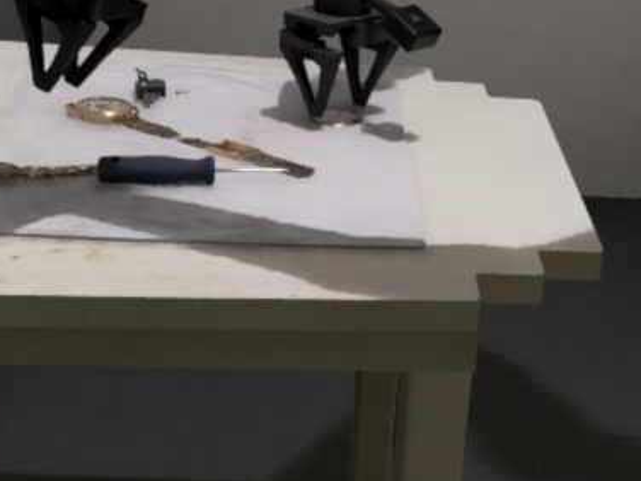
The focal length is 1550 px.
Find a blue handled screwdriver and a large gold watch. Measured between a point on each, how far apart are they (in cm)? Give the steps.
Blue handled screwdriver: at (130, 166), depth ~ 129.9 cm
Large gold watch: at (115, 115), depth ~ 145.9 cm
Gap in the image plane ~ 7.3 cm
Depth gap = 145.9 - 129.9 = 16.0 cm
Straight-line distance = sqrt(gap in the image plane**2 + depth gap**2) = sqrt(7.3**2 + 16.0**2) = 17.6 cm
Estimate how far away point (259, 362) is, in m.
1.19
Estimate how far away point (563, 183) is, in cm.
142.5
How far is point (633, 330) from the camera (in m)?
2.97
